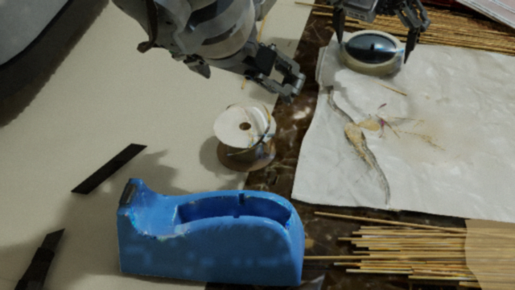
The breadth of the blue tape dispenser @ [273, 239] is about 0.099 meters.
Measured from the camera, the black utility knife @ [36, 279] is 0.680 meters away.
The span of the blue tape dispenser @ [273, 239] along its longest direction is 0.193 meters.
Ranking the blue tape dispenser @ [273, 239] and the pale yellow plant scrap @ [364, 124] by depth, the farther comes out as the pale yellow plant scrap.
